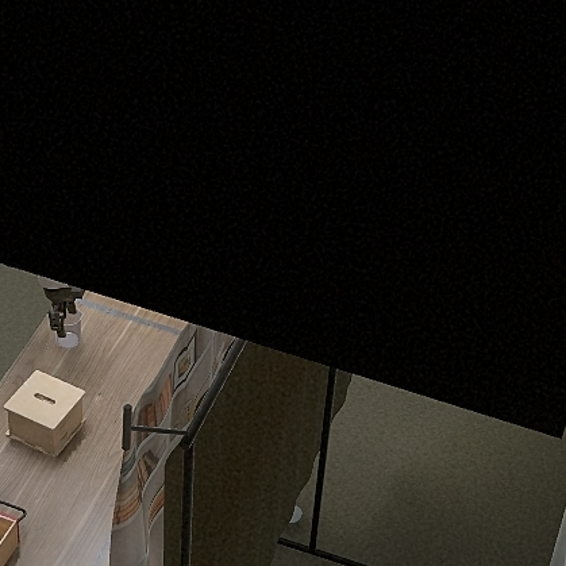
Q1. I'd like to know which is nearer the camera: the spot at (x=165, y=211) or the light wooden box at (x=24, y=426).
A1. The spot at (x=165, y=211).

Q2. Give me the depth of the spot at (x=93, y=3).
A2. 2.88 m.

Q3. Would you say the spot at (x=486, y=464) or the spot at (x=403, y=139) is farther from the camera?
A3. The spot at (x=486, y=464).

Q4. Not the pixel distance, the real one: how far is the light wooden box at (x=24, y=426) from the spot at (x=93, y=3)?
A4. 1.60 m.

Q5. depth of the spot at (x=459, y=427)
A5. 5.55 m.

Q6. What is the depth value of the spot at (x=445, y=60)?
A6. 2.82 m.

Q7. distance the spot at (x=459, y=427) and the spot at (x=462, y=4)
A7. 2.80 m.

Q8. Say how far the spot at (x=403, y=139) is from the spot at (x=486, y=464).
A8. 2.94 m.

